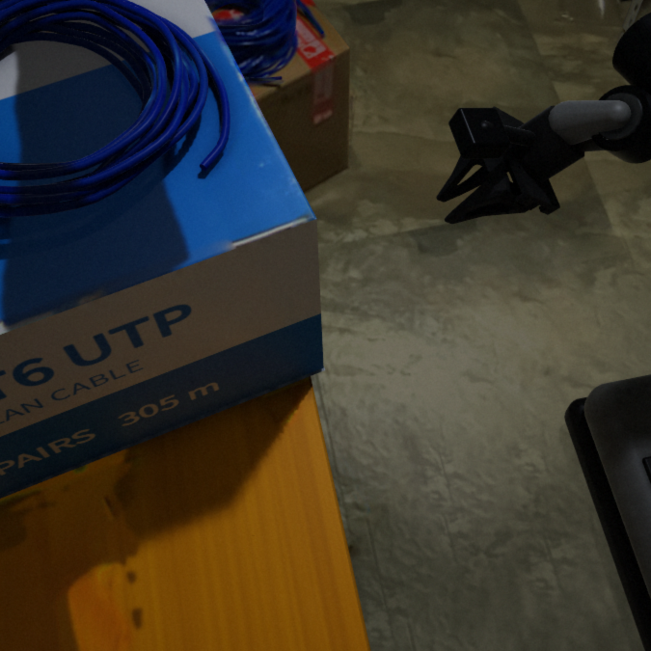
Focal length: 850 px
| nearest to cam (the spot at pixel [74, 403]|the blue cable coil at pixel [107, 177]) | The blue cable coil at pixel [107, 177] |
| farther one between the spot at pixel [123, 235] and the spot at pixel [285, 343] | The spot at pixel [285, 343] |
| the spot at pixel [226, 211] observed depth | 55.8cm |
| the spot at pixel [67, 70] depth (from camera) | 61.5cm |
